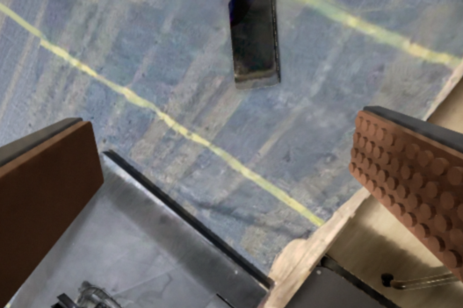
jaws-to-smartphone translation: right 6.0 cm / up 1.8 cm / forward 43.6 cm
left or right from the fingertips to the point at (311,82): right
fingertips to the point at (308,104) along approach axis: 39.1 cm
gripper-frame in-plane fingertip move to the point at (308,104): right 15.7 cm / down 7.1 cm
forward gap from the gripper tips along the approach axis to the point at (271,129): 39.6 cm
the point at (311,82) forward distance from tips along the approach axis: 40.1 cm
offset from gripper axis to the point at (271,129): right 9.5 cm / down 11.6 cm
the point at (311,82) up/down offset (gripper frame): down 3.5 cm
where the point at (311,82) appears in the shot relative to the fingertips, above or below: above
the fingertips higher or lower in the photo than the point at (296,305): higher
